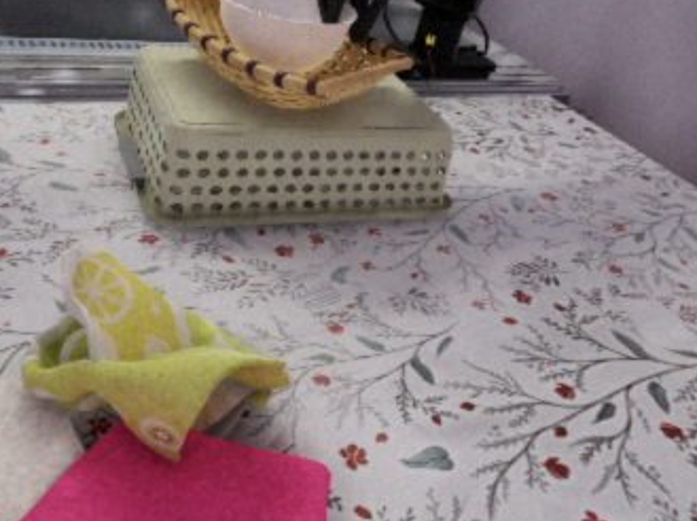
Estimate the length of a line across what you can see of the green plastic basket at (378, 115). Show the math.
True size ≈ 30.2 cm
Edges: (119, 136), (453, 136)
Size in pixels = 453 - 119 = 334 px
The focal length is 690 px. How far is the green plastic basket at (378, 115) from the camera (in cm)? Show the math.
Distance = focal length · true size / size in pixels = 690 · 30.2 / 334 = 62.4 cm
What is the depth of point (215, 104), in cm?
55.2
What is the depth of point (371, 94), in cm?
64.2
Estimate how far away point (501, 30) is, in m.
1.182
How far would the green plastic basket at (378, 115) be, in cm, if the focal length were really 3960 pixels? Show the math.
Distance = focal length · true size / size in pixels = 3960 · 30.2 / 334 = 358.1 cm
